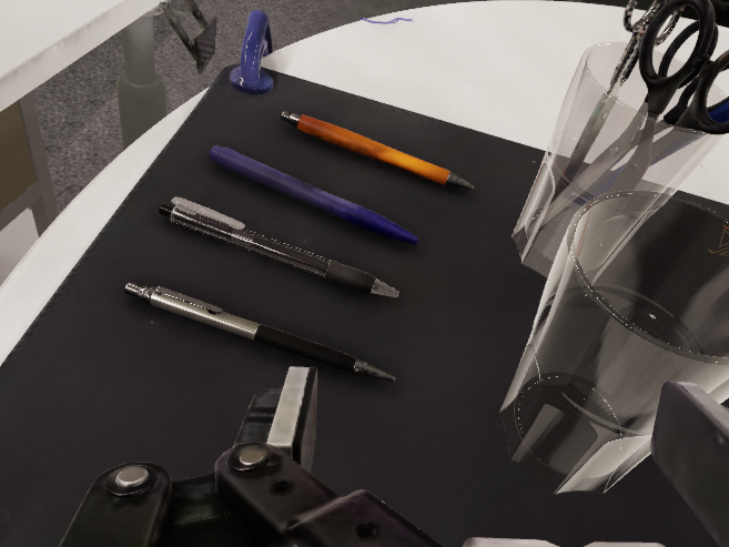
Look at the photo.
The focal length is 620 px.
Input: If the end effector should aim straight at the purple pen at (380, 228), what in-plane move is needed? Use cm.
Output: Left 2.5 cm, up 0.2 cm
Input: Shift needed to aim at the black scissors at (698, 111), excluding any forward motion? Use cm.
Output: Right 11.4 cm, up 6.8 cm
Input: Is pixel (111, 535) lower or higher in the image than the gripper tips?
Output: Lower
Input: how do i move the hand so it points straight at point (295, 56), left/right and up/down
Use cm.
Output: Left 8.8 cm, up 10.3 cm
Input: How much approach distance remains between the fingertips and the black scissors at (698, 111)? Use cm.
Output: 12.6 cm
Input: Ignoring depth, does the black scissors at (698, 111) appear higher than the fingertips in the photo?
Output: Yes
